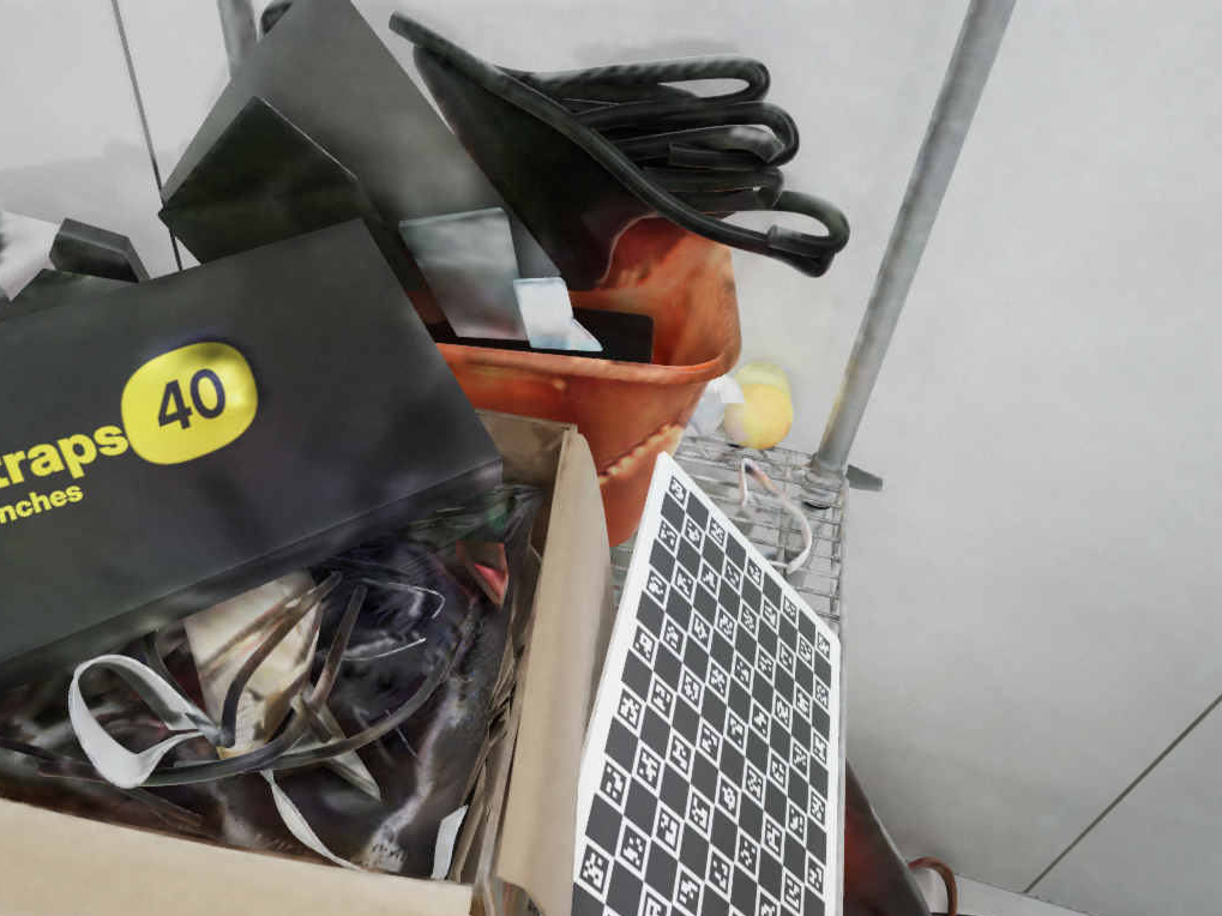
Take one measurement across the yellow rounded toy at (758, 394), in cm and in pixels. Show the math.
True size: about 7.7 cm
Edges: (758, 362), (758, 449)
Size in the image = 449 - 362 = 87 px
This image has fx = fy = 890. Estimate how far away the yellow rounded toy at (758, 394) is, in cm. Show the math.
Depth = focal length * true size / size in the image = 890 * 7.7 / 87 = 78.8 cm
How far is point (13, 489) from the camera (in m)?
0.345
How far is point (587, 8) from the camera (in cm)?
66.0
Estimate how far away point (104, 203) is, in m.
0.916
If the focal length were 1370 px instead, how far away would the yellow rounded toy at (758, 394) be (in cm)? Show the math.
Depth = focal length * true size / size in the image = 1370 * 7.7 / 87 = 121.3 cm
